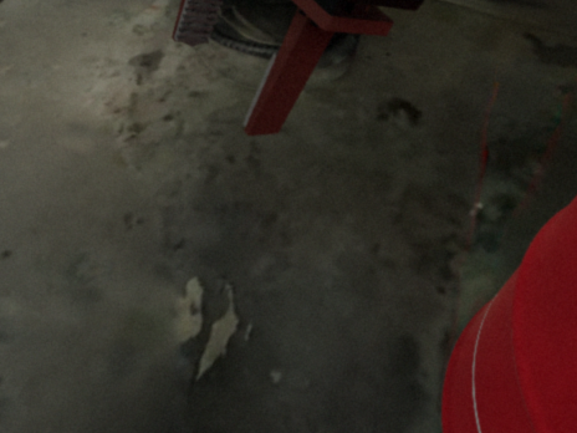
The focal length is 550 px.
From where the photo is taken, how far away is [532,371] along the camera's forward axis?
0.592m

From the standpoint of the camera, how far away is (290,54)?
22.6 centimetres

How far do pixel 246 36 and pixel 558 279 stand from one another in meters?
0.887

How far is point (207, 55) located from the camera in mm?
1257

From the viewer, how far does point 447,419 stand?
0.837m

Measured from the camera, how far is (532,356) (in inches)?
23.44

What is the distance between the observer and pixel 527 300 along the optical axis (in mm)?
633

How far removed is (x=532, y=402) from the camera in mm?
584

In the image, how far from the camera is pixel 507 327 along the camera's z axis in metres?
0.675

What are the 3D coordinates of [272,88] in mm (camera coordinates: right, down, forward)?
(-7, -57, 238)

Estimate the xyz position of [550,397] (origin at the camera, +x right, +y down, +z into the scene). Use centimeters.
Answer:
(25.8, 17.7, 56.1)

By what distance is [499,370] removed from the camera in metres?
0.676

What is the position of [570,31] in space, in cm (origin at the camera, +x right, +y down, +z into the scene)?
(76.1, -50.1, 145.8)
